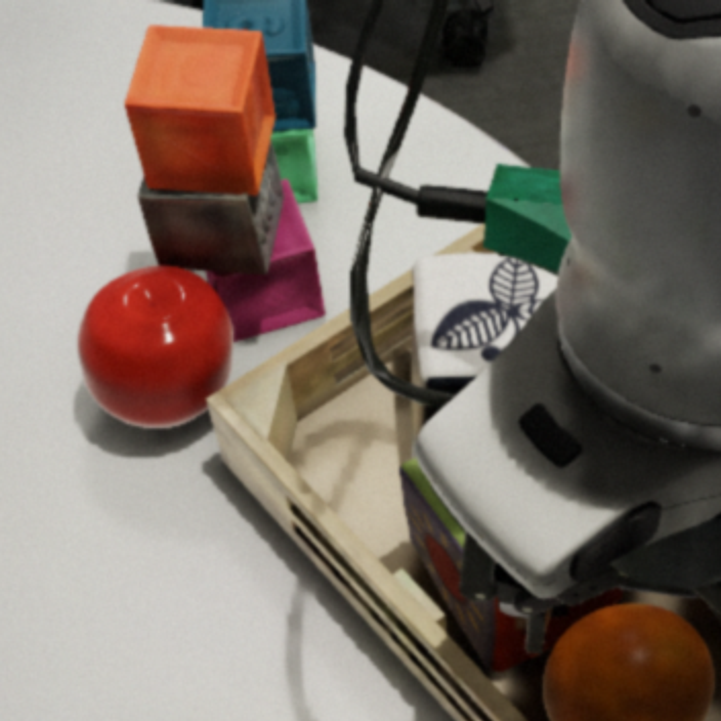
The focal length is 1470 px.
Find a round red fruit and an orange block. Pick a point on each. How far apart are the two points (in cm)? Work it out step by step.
Round red fruit: pixel (136, 371), depth ≈ 70.4 cm
Orange block: pixel (199, 142), depth ≈ 67.8 cm
Difference across the image ≈ 10.9 cm
Depth difference = 70.4 - 67.8 = 2.6 cm
Distance = √(difference across the image² + depth difference²) = √(10.9² + 2.6²) = 11.2 cm
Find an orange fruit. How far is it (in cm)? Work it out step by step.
Pixel: (617, 676)
Opposite edges: (543, 685), (714, 685)
Apparent span = 714 - 543 = 171 px
Physical span ≈ 7.2 cm
Distance = focal length · physical span / apparent span = 1470 · 7.2 / 171 = 61.9 cm
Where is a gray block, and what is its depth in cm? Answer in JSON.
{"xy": [207, 236], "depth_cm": 72.9}
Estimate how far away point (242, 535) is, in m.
0.726
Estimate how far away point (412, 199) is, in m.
0.521
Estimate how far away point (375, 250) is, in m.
0.824
